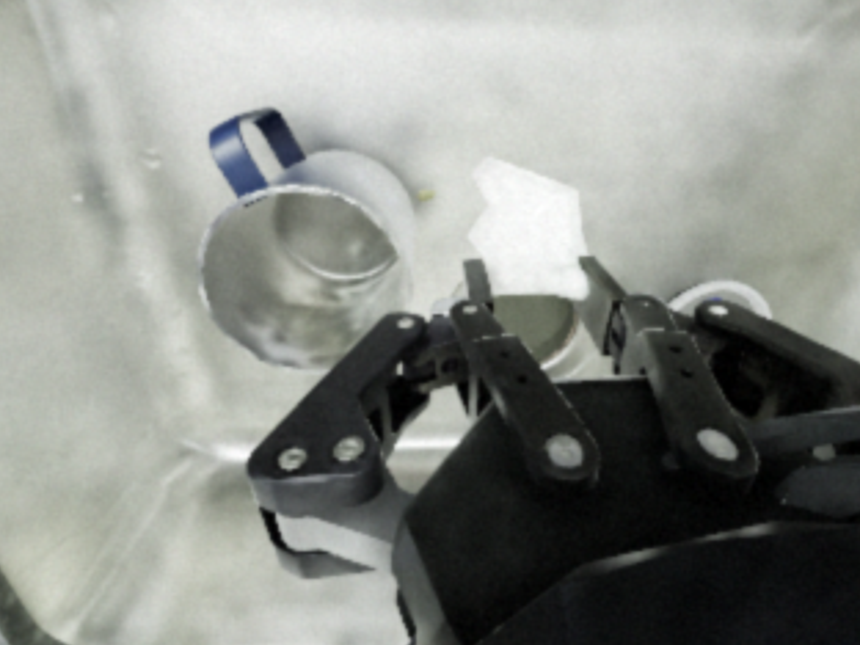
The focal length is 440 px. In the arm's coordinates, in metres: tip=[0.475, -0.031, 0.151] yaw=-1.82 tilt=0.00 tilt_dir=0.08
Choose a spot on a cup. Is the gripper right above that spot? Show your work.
Cup: at (301, 268)
Going straight down, the gripper lands at: (492, 200)
Error right in the picture ≈ -0.123 m
Error up in the picture ≈ -0.036 m
Picture right, in the arm's axes = (cos(yaw), sin(yaw)) = (cos(-1.82), sin(-1.82)) = (-0.247, -0.969)
Picture up, in the arm's axes = (-sin(yaw), cos(yaw)) = (0.969, -0.247)
Move = error right × picture right + error up × picture up = -0.123 × (-0.247, -0.969) + (-0.036) × (0.969, -0.247) = (-0.005, 0.128) m
Goal = tip + move = (0.475, -0.031) + (-0.005, 0.128) = (0.470, 0.097) m
Length of the move = √((-0.005)² + 0.128²) = 0.128 m
Lined up (within 0.02 m)? 0.128 ≥ 0.02, so no
